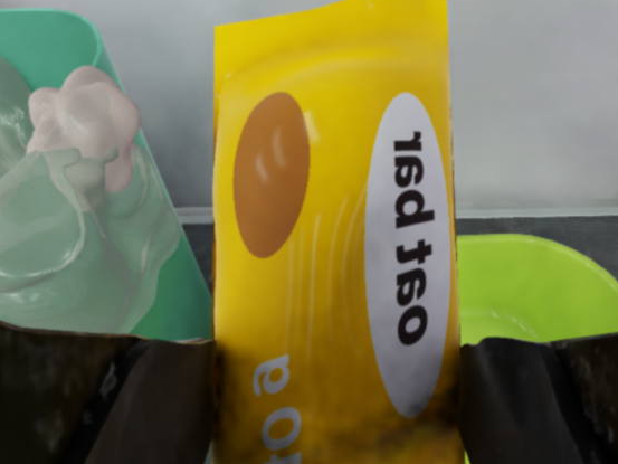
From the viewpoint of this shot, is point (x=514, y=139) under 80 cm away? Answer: yes
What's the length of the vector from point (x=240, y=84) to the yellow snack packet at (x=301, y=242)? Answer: 4.8 cm
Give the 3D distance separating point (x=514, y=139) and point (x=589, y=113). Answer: 6.5 cm
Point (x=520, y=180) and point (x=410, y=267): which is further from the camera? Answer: point (x=520, y=180)
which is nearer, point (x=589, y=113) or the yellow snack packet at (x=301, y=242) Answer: the yellow snack packet at (x=301, y=242)
